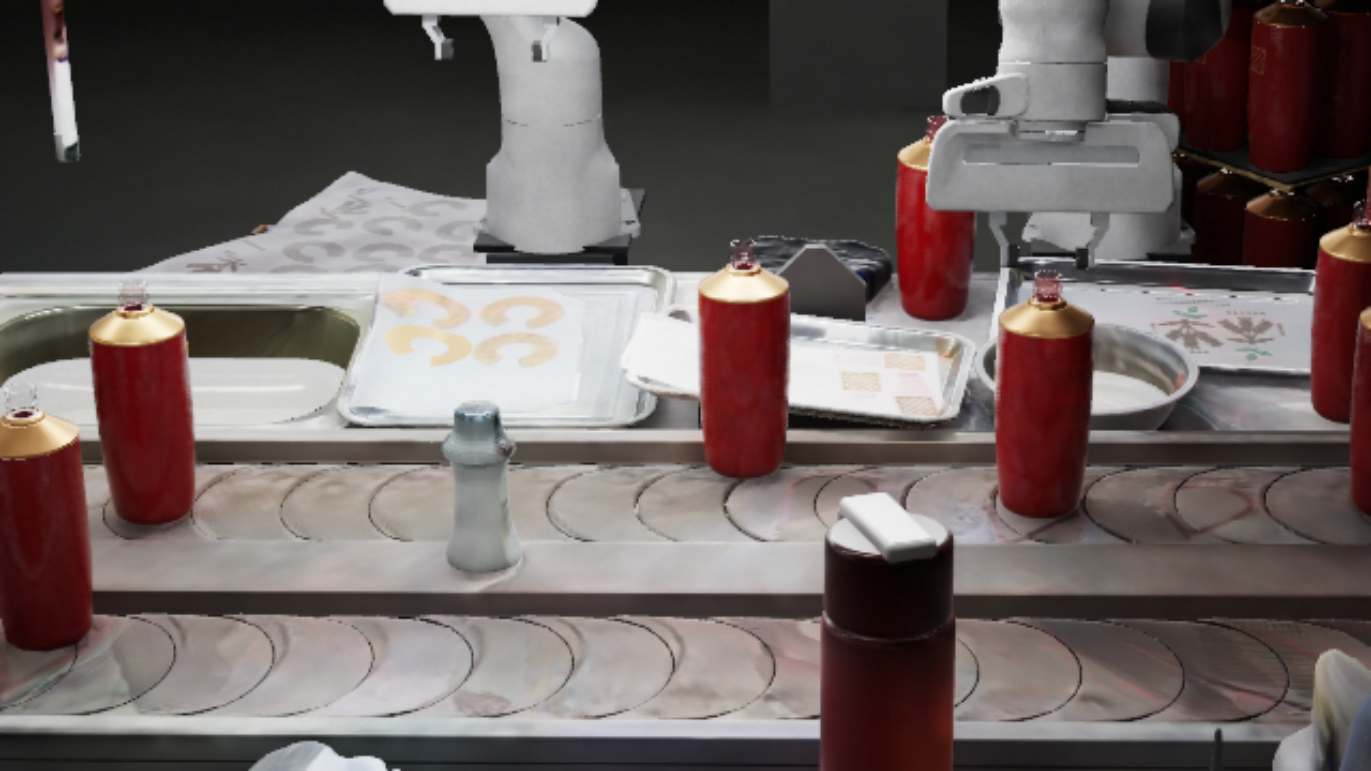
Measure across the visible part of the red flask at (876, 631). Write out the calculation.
Actual size ≈ 8.2 cm
Endpoints: (820, 631), (955, 631)
Apparent size = 955 - 820 = 135 px
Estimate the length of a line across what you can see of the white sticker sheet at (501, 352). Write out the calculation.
Actual size ≈ 21.1 cm
Endpoints: (366, 340), (577, 359)
Apparent size = √((577 - 366)² + (359 - 340)²) = 212 px
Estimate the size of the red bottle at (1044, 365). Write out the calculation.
Actual size ≈ 20.8 cm
Endpoints: (1038, 517), (1049, 270)
Apparent size = √((1049 - 1038)² + (517 - 270)²) = 247 px
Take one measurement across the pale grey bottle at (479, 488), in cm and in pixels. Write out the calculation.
Actual size ≈ 11.4 cm
Endpoints: (476, 437), (485, 573)
Apparent size = √((485 - 476)² + (573 - 437)²) = 136 px
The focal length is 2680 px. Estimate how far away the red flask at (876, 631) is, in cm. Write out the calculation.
Distance = focal length · actual size / apparent size = 2680 · 8.2 / 135 = 162.8 cm
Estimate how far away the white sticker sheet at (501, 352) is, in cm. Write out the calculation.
Distance = focal length · actual size / apparent size = 2680 · 21.1 / 212 = 266.7 cm
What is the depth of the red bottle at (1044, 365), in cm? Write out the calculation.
Distance = focal length · actual size / apparent size = 2680 · 20.8 / 247 = 225.7 cm
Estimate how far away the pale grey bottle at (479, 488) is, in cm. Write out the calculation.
Distance = focal length · actual size / apparent size = 2680 · 11.4 / 136 = 224.6 cm
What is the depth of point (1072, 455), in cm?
221.9
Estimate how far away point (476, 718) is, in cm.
192.7
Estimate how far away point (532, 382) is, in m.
2.599
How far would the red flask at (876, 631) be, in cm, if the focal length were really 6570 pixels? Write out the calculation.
Distance = focal length · actual size / apparent size = 6570 · 8.2 / 135 = 399.1 cm
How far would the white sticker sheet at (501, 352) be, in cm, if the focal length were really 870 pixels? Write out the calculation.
Distance = focal length · actual size / apparent size = 870 · 21.1 / 212 = 86.6 cm
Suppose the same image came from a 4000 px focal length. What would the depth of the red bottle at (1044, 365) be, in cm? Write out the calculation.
Distance = focal length · actual size / apparent size = 4000 · 20.8 / 247 = 336.8 cm
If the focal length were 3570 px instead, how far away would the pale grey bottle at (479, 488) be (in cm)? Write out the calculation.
Distance = focal length · actual size / apparent size = 3570 · 11.4 / 136 = 299.2 cm
